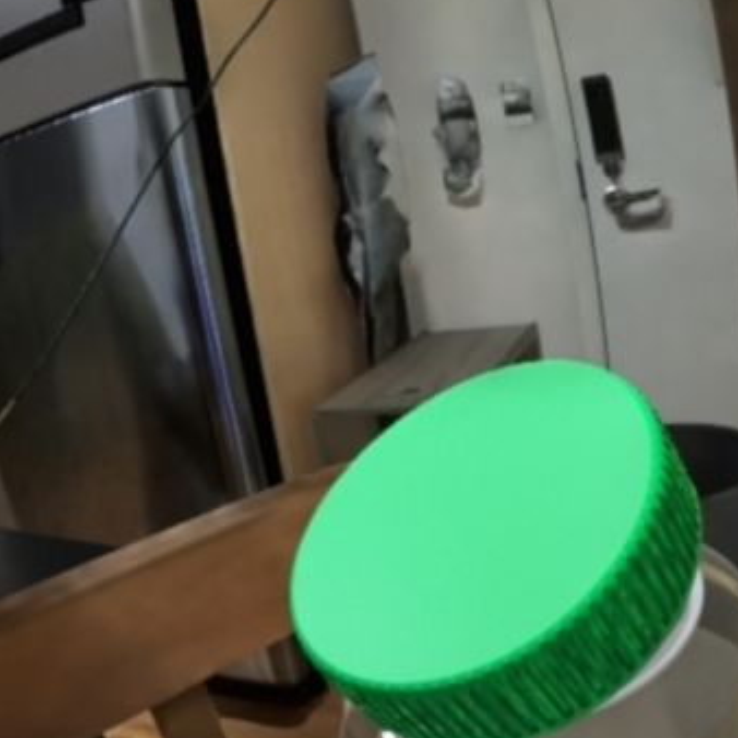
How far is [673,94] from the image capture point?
5.096ft

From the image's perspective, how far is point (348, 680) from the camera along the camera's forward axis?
9.1cm

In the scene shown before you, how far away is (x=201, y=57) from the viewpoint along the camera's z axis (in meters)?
1.22

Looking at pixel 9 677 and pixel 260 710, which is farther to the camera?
pixel 260 710

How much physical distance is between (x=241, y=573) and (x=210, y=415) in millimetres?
983

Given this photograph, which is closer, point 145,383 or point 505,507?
point 505,507

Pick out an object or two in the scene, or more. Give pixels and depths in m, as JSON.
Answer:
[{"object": "chair", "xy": [162, 597], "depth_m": 0.262}, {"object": "green lid", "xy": [466, 509], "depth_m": 0.103}]

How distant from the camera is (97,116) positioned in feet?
3.83

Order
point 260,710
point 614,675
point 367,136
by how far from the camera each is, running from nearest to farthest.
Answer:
1. point 614,675
2. point 260,710
3. point 367,136

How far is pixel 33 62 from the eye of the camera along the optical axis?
1188mm

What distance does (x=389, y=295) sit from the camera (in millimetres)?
1676

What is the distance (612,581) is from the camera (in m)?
0.08

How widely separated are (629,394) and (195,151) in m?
1.20

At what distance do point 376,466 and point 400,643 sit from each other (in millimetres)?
38

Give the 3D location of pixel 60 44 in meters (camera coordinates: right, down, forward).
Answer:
(-0.526, -0.556, 1.156)

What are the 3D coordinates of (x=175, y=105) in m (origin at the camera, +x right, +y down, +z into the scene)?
(-0.310, -0.425, 1.159)

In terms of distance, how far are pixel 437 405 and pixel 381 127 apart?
157.7cm

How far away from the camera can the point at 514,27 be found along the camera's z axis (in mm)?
1661
